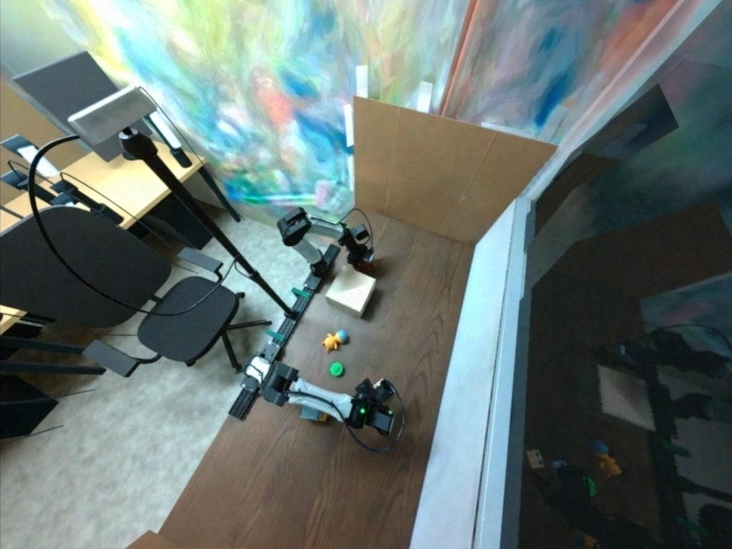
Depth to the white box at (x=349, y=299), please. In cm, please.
100.6cm.
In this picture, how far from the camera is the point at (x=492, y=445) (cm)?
54.1cm.
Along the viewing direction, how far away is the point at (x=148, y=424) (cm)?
144.8cm.
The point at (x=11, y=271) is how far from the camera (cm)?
82.5cm.
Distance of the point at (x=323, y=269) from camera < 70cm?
No.
